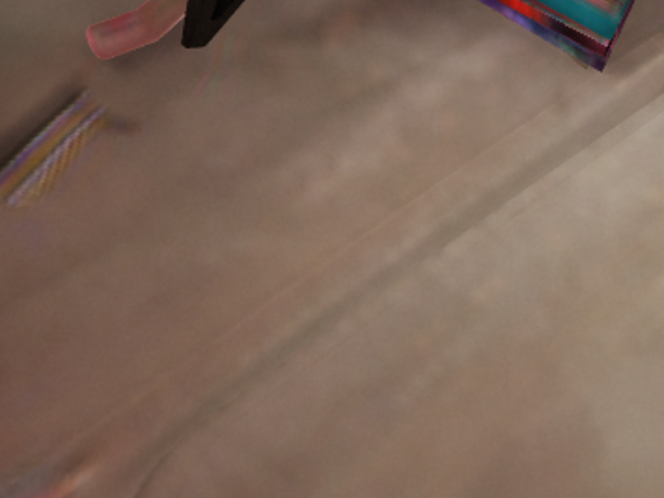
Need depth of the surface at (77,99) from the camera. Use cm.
around 38.7 centimeters

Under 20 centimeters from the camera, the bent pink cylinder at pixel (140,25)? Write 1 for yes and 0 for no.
0

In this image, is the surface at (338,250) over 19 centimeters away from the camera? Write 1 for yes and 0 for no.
1

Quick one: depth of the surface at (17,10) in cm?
around 41.2 centimeters

